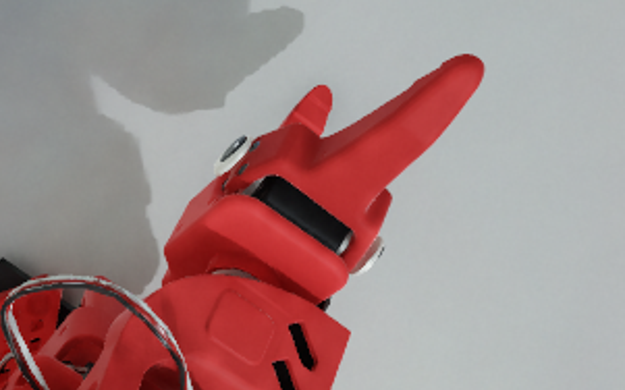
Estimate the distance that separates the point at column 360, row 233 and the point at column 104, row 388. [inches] 3.4 inches
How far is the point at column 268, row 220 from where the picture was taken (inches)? 11.8 inches
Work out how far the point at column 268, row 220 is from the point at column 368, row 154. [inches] 1.5 inches
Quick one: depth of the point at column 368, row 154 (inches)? 11.2 inches
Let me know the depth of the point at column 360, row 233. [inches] 12.0 inches
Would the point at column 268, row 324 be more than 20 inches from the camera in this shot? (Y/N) N
